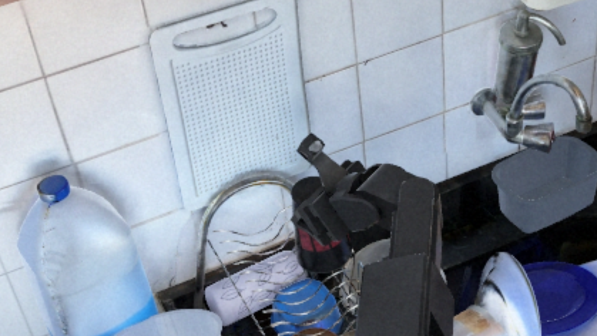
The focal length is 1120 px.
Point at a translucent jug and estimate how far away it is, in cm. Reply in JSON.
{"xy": [110, 292], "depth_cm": 163.4}
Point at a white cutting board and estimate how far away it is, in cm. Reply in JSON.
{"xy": [217, 121], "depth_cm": 167.6}
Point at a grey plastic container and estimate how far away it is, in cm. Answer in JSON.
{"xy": [557, 172], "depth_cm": 205.5}
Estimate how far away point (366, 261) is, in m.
1.87
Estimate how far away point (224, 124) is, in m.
1.69
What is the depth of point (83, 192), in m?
1.58
